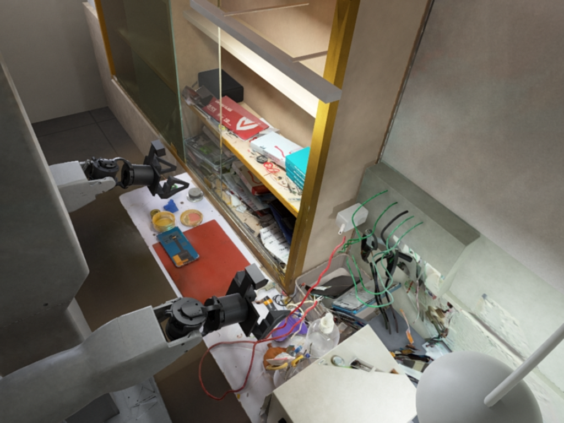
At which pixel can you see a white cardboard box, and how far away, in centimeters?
(272, 150), 101.7 centimeters

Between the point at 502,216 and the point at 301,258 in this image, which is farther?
the point at 301,258

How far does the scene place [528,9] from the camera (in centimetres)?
52.0

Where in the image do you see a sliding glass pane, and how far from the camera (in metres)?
(151, 53), 1.211 metres

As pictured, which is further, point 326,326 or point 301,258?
point 301,258

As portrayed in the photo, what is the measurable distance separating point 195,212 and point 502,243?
827mm

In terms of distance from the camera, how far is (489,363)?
1.605ft

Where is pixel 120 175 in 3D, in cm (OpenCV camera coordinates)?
(-96.3, -21.5, 232.5)

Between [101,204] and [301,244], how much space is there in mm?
1648

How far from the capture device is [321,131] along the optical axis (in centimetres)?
66.6

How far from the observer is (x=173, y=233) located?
1.11 meters

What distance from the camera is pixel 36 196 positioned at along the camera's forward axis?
1.852 ft

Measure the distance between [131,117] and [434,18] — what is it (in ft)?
6.92

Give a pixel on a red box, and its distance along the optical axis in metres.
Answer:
(250, 125), 1.084 metres

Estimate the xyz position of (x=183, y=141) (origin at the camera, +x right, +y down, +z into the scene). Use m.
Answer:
(-0.319, -0.225, 1.257)

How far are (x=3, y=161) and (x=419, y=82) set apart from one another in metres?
0.66

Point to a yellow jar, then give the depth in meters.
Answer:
(163, 217), 1.158 meters

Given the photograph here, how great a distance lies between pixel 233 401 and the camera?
58.22 inches

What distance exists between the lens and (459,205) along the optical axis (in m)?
0.72

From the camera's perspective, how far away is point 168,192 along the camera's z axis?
3.541 feet

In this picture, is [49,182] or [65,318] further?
[65,318]
